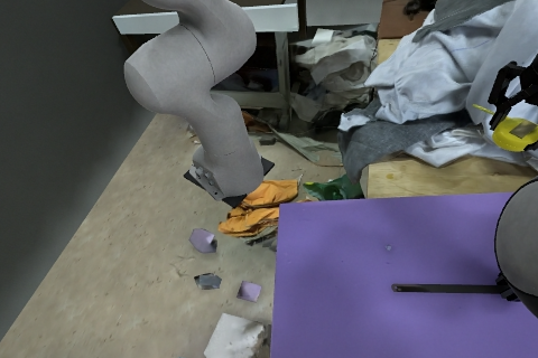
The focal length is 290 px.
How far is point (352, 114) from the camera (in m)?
0.818
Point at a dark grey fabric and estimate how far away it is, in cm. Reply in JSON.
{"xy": [410, 131], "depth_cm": 70.4}
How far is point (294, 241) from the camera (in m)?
0.504
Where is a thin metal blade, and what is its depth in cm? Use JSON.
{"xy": [466, 288], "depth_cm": 40.6}
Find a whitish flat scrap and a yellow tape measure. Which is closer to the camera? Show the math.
Whitish flat scrap: at (232, 352), depth: about 119.9 cm
Yellow tape measure: at (527, 135), depth: about 45.2 cm
Compare the depths: 45.2 < 119.9
Closer to the camera: yellow tape measure
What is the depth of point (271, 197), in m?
1.545
